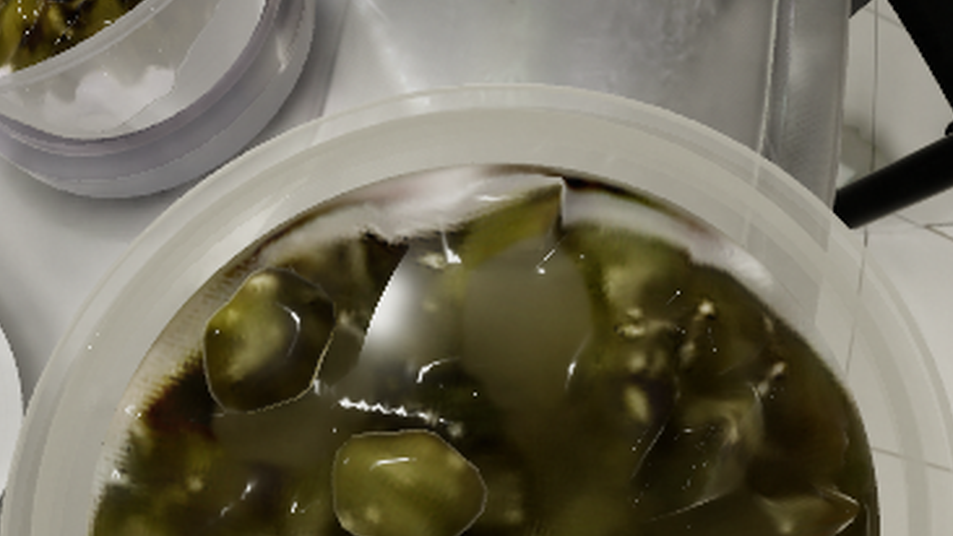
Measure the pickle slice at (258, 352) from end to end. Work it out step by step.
True size ≈ 2.9 cm
Edges: (215, 400), (319, 288)
Size in pixels = √((319 - 215)² + (400 - 288)²) = 153 px
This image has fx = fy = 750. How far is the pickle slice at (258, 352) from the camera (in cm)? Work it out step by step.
Depth = focal length · true size / size in pixels = 750 · 2.9 / 153 = 14.2 cm
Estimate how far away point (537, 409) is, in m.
0.15
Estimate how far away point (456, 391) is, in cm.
14.4
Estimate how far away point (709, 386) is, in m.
0.15
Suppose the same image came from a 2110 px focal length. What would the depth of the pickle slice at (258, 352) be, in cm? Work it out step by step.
Depth = focal length · true size / size in pixels = 2110 · 2.9 / 153 = 40.0 cm
